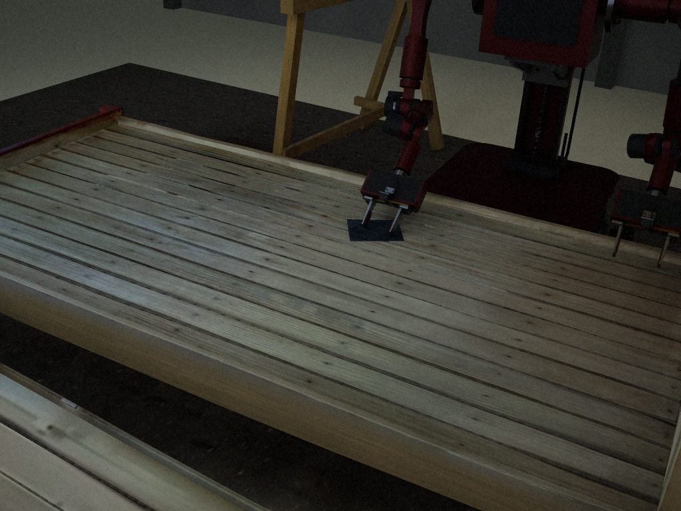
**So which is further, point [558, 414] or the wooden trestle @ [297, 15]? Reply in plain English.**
Of point [558, 414] and the wooden trestle @ [297, 15], the one farther from the camera is the wooden trestle @ [297, 15].

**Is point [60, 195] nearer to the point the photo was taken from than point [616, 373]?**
no

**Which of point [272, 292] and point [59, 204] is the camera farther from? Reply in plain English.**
Checking point [272, 292] against point [59, 204], the farther from the camera turns out to be point [59, 204].

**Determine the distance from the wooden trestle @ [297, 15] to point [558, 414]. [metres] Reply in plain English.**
Measured point to point, the wooden trestle @ [297, 15] and point [558, 414] are 1.92 m apart.

